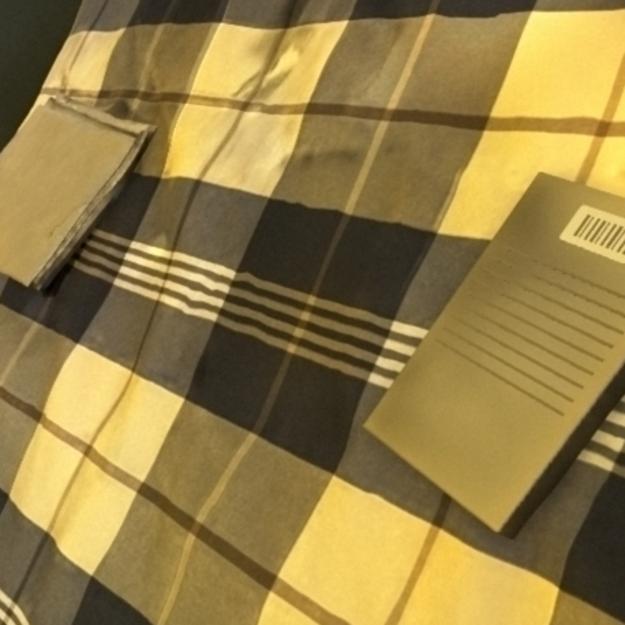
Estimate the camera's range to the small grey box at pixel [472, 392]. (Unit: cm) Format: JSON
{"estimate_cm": 41.8}
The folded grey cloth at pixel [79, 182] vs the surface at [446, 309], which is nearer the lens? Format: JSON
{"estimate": "surface at [446, 309]"}
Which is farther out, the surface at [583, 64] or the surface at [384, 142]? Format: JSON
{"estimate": "surface at [384, 142]"}
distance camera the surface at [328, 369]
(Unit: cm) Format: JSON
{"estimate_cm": 51.1}
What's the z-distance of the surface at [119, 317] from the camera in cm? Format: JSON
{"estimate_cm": 66.7}
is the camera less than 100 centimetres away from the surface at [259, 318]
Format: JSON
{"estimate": true}
